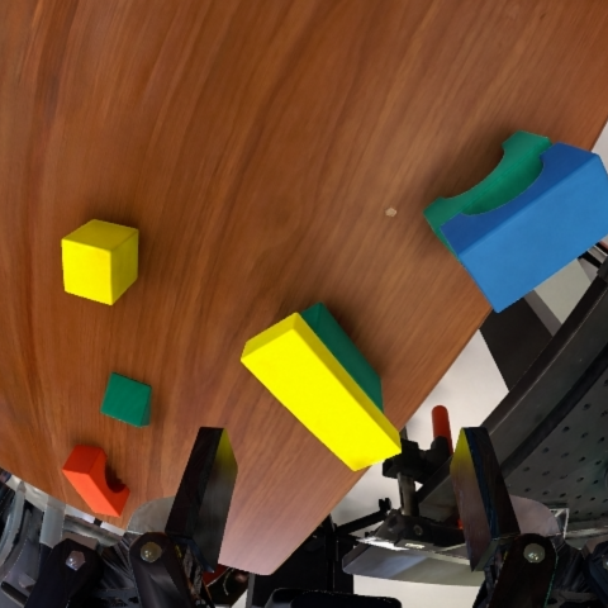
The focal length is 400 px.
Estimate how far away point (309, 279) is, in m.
0.195
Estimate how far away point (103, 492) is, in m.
0.254
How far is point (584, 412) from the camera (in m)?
0.265
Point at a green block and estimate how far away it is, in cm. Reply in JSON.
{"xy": [137, 411], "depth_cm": 22.3}
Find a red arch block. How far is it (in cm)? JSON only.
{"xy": [80, 471], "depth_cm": 24.1}
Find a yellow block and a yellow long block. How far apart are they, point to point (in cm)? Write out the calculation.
Yellow block: at (100, 274), depth ≈ 15.9 cm
Yellow long block: at (321, 388), depth ≈ 17.0 cm
Gap in the image plane ≈ 11.2 cm
Depth gap = 17.0 - 15.9 = 1.1 cm
Straight-line distance = √(gap in the image plane² + depth gap²) = √(11.2² + 1.1²) = 11.3 cm
